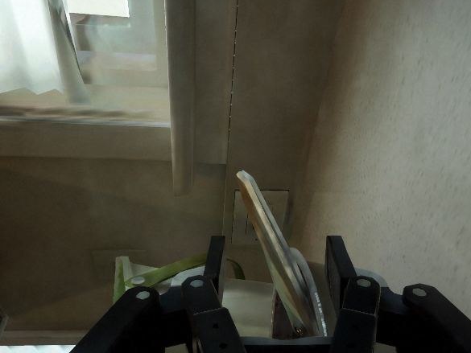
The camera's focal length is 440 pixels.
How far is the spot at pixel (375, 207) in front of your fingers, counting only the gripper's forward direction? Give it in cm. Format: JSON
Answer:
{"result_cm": 12.4}
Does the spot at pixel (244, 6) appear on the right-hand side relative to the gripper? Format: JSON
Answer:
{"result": false}
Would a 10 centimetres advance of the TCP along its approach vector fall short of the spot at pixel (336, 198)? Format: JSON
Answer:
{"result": true}
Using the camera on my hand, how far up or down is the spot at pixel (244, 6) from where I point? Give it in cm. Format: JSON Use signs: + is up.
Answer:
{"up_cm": 11.5}
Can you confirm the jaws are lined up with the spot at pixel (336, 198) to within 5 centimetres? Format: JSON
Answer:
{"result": false}
